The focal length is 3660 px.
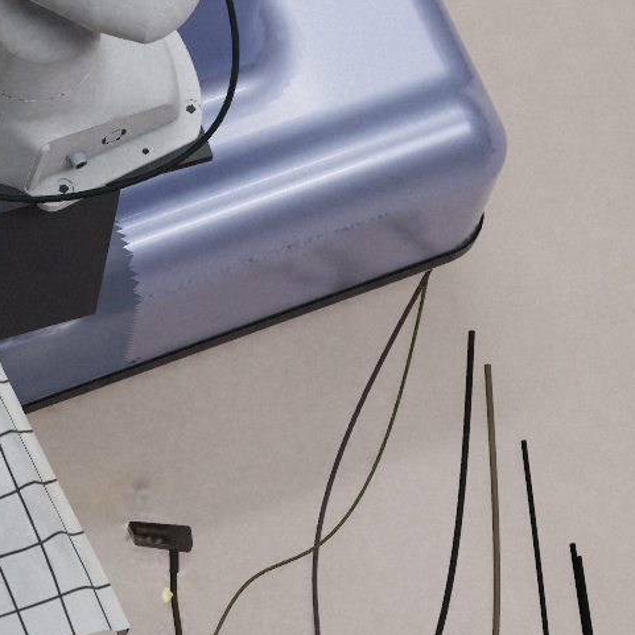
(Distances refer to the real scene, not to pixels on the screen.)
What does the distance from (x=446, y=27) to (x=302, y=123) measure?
185mm

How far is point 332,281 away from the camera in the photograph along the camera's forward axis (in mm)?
3642

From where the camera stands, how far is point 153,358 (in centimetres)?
362.1

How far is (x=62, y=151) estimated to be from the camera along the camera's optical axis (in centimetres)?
301.8

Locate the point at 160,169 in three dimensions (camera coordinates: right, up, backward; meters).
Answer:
(-0.119, 0.112, -2.765)

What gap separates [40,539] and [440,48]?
2.731 feet

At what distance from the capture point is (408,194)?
11.558 feet

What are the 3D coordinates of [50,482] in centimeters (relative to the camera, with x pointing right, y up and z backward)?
(-21.9, -13.6, -299.8)

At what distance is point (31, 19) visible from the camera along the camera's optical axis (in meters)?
2.852

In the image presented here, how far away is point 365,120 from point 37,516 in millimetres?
712

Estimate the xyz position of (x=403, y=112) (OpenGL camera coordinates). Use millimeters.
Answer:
(83, 197, -3518)

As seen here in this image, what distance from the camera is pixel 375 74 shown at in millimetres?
3546

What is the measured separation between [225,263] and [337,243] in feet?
0.419

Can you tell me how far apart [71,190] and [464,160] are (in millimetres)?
585

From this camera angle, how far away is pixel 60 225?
3.157 meters

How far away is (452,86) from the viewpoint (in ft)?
11.631

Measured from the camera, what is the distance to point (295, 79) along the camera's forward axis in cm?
353.3
